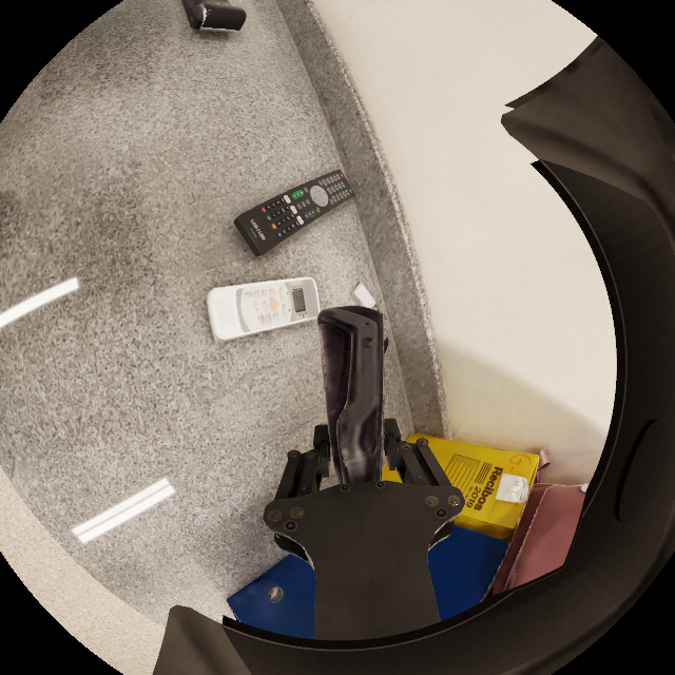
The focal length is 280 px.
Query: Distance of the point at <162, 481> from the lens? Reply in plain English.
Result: The range from the camera to the point at <162, 481> is 21.3 cm.
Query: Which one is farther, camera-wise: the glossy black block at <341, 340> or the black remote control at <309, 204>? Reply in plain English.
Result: For the glossy black block at <341, 340> versus the black remote control at <309, 204>, the deeper object is the black remote control.
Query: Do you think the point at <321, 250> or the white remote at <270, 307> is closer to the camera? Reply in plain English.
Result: The nearer to the camera, of the point at <321, 250> and the white remote at <270, 307>, is the white remote at <270, 307>.
